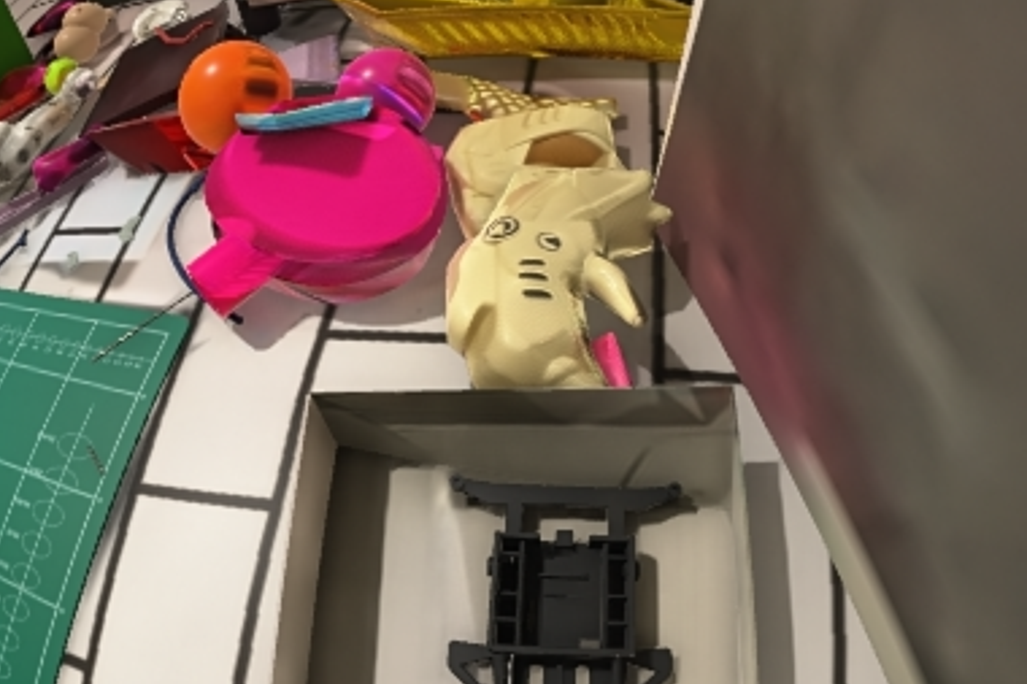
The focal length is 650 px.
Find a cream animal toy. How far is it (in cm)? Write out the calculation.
Position in the image: (585, 217)
Opposite edges: (459, 248), (650, 245)
Span in the image = √((650 - 459)² + (248 - 245)²) = 191 px
Actual span ≈ 7.4 cm
Depth = focal length · actual span / span in the image = 650 · 7.4 / 191 = 25.2 cm
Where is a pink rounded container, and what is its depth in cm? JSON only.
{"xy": [333, 204], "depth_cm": 25.0}
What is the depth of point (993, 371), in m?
0.130
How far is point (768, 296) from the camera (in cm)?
22.0
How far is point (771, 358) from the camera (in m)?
0.229
